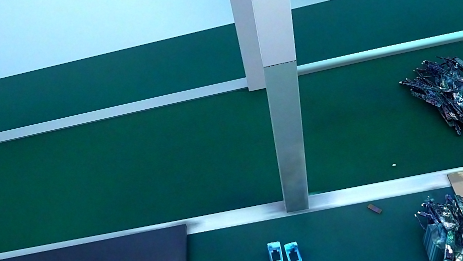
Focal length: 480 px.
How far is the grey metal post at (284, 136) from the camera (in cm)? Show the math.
True size: about 5.4 cm
Endpoints: (274, 138), (302, 134)
Size in pixels = sqrt((302 - 274)^2 + (138 - 134)^2) = 28 px
Depth = focal length * true size / size in pixels = 480 * 5.4 / 28 = 92.6 cm
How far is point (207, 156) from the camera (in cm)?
124.8
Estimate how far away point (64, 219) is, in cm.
121.6
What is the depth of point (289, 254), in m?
1.016
